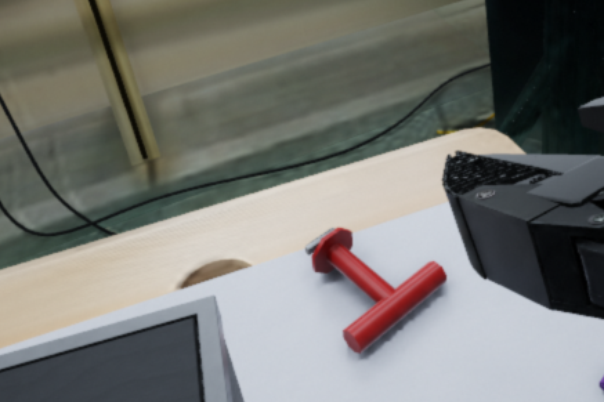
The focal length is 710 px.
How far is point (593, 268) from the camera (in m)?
0.167
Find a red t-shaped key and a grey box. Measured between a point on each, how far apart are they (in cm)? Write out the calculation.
Red t-shaped key: pixel (360, 330), depth ≈ 37.8 cm
Grey box: pixel (219, 370), depth ≈ 19.9 cm
Difference in the image plane ≈ 5.9 cm
Depth difference = 37.8 - 19.9 = 17.9 cm
Straight-line distance = √(difference in the image plane² + depth difference²) = √(5.9² + 17.9²) = 18.8 cm
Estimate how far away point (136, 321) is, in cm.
21.8
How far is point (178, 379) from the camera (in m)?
0.198
